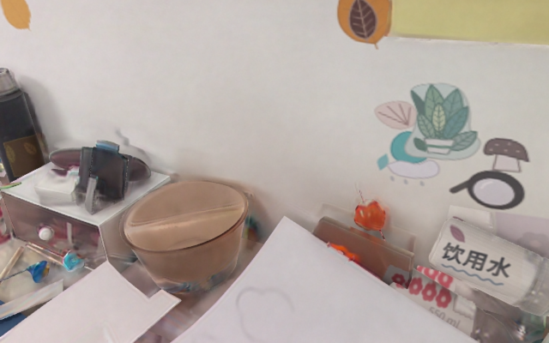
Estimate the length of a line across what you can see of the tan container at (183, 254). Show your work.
Actual size ~ 16.2 cm
Opposite edges: (120, 221), (239, 247)
Size in pixels = sqrt((239 - 120)**2 + (247 - 221)**2) = 122 px
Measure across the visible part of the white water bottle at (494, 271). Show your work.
Actual size ~ 6.1 cm
Opposite edges: (485, 293), (508, 241)
Size in pixels = sqrt((508 - 485)**2 + (293 - 241)**2) = 57 px
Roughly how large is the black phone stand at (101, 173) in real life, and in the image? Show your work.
Actual size ~ 10.1 cm
Opposite edges: (97, 211), (105, 139)
Size in pixels = sqrt((105 - 97)**2 + (211 - 139)**2) = 72 px
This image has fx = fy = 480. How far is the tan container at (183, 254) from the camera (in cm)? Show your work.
Depth = focal length * actual size / size in pixels = 480 * 16.2 / 122 = 63.7 cm
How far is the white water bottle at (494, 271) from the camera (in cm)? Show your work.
Depth = focal length * actual size / size in pixels = 480 * 6.1 / 57 = 51.4 cm
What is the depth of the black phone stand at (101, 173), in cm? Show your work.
Depth = focal length * actual size / size in pixels = 480 * 10.1 / 72 = 67.3 cm
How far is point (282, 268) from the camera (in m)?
0.559
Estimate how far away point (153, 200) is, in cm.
70.2
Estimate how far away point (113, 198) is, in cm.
65.8
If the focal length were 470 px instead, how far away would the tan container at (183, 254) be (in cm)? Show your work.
Depth = focal length * actual size / size in pixels = 470 * 16.2 / 122 = 62.4 cm
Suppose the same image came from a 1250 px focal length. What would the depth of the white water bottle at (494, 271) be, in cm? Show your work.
Depth = focal length * actual size / size in pixels = 1250 * 6.1 / 57 = 133.8 cm
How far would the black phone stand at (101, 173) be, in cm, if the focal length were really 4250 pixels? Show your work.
Depth = focal length * actual size / size in pixels = 4250 * 10.1 / 72 = 596.2 cm
